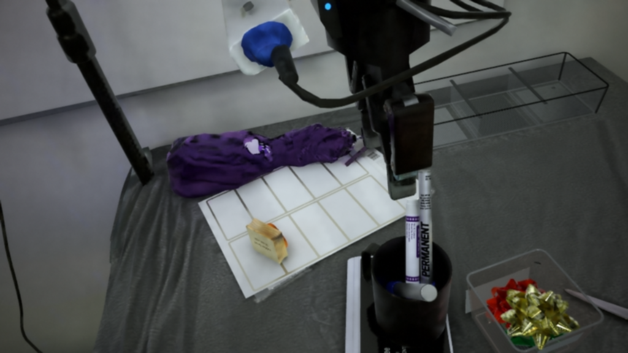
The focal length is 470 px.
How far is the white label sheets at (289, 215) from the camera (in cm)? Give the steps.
Physical size ≈ 27.7 cm
Opposite edges: (222, 250), (377, 172)
Size in pixels = √((377 − 222)² + (250 − 172)²) = 174 px
Distance = focal length × physical size ÷ size in pixels = 470 × 27.7 ÷ 174 = 74.8 cm
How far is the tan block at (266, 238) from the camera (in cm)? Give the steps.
Physical size ≈ 6.8 cm
Opposite edges: (249, 223), (285, 256)
Size in pixels = √((285 − 249)² + (256 − 223)²) = 49 px
Distance = focal length × physical size ÷ size in pixels = 470 × 6.8 ÷ 49 = 65.2 cm
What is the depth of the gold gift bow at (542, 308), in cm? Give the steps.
Physical size ≈ 5.1 cm
Opposite edges: (531, 336), (551, 290)
Size in pixels = √((551 − 531)² + (336 − 290)²) = 50 px
Distance = focal length × physical size ÷ size in pixels = 470 × 5.1 ÷ 50 = 47.9 cm
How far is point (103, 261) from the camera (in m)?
1.093
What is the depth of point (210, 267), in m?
0.682
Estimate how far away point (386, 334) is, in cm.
53.3
